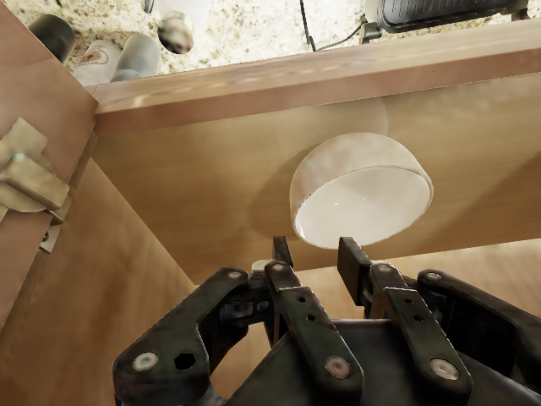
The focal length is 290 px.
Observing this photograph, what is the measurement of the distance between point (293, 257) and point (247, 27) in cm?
51.8

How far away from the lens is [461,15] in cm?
55.8

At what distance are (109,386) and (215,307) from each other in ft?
0.60

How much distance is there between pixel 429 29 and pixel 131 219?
76.3cm

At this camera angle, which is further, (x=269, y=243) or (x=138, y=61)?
(x=138, y=61)

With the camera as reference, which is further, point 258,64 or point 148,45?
point 148,45

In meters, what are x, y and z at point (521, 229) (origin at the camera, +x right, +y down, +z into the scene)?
(0.350, 0.037, 0.397)

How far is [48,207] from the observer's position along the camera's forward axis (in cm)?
14.2

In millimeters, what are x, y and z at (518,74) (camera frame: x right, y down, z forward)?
(173, -90, 199)

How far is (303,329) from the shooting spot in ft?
0.26

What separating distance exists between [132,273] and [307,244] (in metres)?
0.21

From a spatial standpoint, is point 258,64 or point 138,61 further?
point 138,61

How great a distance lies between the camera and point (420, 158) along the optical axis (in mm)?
265

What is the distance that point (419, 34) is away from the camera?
2.201 feet

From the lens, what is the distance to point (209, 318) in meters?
0.09

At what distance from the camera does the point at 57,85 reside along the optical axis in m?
0.17

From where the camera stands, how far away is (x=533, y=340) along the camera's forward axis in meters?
0.08
